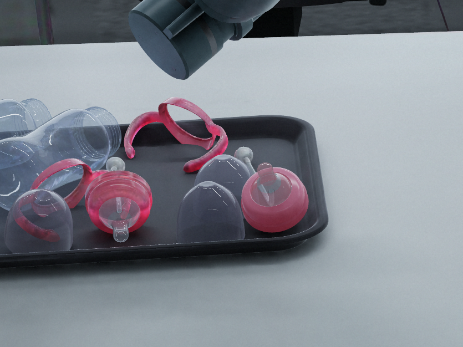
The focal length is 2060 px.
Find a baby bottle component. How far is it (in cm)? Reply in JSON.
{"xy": [274, 190], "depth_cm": 180.6}
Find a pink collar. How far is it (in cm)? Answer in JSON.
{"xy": [133, 211], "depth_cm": 181.5}
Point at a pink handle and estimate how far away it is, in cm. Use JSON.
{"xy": [164, 118], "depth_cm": 202.8}
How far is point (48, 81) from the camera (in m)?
2.251
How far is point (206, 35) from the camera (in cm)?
170.7
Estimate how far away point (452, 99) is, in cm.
211.1
